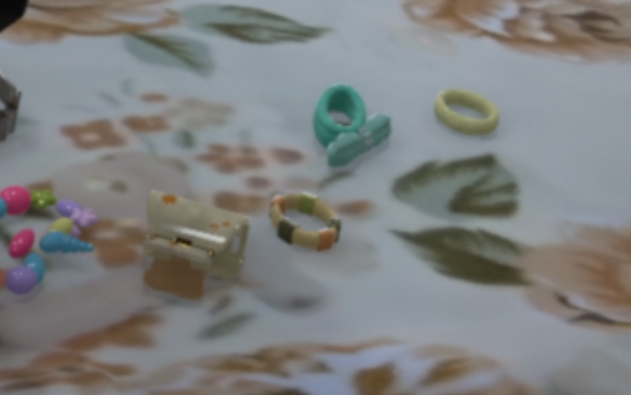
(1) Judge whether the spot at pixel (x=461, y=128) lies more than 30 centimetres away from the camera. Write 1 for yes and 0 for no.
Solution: 1
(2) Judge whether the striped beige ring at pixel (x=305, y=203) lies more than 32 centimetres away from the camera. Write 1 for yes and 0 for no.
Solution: 1
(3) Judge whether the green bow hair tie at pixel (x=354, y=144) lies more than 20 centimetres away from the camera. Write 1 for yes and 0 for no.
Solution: 1
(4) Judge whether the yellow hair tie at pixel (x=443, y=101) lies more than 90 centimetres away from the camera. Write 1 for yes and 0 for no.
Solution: 0
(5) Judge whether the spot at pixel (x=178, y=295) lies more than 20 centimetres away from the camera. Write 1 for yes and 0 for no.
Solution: 1
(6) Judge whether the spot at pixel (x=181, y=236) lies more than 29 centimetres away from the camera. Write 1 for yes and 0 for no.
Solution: 1
